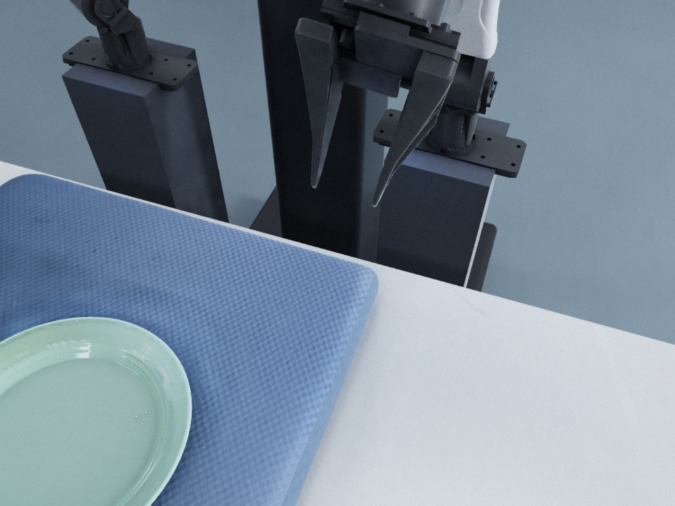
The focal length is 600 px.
Are the camera and pixel (64, 314) separated by more than 26 cm? Answer: yes
Determine whether pixel (539, 187) or pixel (176, 200) is closer to the camera. Answer: pixel (176, 200)
Checking: how far is pixel (567, 310) from my camera right now? Answer: ~168.5 cm
quick check: pixel (100, 234) or pixel (330, 352) closer to cam? Answer: pixel (330, 352)
